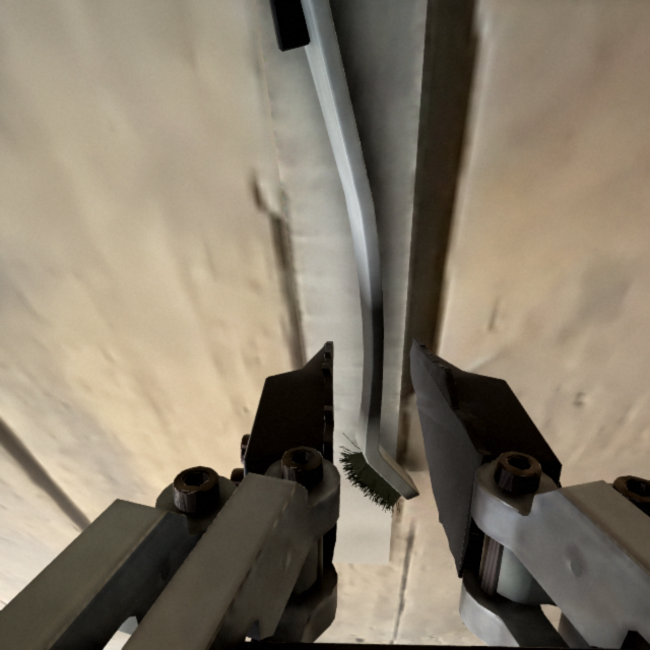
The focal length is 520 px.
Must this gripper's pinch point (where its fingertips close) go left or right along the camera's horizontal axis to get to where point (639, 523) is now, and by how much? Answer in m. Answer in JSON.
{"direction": "right", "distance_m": 0.018}

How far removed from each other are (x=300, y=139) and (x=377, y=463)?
0.426 feet

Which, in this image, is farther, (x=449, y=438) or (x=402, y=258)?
(x=402, y=258)

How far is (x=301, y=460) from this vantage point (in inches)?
2.68

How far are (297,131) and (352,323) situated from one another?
68 millimetres

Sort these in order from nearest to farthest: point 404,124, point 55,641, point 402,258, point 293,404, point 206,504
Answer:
point 55,641
point 206,504
point 293,404
point 404,124
point 402,258

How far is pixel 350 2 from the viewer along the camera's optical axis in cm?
10.7

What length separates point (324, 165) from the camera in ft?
0.437

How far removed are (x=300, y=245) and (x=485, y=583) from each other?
105mm

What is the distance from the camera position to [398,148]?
0.421 ft

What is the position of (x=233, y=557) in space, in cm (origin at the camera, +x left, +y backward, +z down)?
(0.8, -4.5, 2.0)

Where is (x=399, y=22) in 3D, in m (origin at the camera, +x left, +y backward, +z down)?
(-0.016, -0.109, -0.063)

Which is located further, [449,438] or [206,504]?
[449,438]

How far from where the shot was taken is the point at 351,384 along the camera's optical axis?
0.646ft

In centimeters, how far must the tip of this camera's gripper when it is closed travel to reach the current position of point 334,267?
3.5

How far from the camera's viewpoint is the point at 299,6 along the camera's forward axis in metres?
0.100

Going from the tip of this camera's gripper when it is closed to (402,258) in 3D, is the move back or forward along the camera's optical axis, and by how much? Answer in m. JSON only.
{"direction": "forward", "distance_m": 0.019}

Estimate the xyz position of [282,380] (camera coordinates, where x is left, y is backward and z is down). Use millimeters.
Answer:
(8, -95, 10)

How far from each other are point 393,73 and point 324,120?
0.76 inches

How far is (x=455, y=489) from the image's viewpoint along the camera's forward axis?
0.082 m

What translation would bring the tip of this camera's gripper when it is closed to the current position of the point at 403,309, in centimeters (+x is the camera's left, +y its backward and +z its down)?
(-1.4, -3.4, -1.1)

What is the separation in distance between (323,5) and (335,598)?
10.0cm

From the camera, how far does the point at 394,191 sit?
13.7cm

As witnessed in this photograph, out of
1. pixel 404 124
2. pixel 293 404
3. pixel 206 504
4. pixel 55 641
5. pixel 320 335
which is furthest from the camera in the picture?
pixel 320 335

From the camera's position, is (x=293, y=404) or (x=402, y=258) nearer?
(x=293, y=404)

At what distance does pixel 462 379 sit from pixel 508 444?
0.021 metres

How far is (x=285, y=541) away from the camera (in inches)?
2.09
